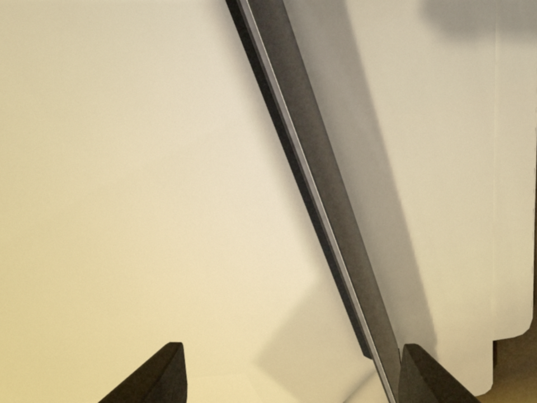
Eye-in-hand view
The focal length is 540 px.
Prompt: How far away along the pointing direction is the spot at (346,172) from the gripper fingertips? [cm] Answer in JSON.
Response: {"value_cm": 20.7}

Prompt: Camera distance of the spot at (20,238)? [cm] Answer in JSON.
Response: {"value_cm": 35.1}

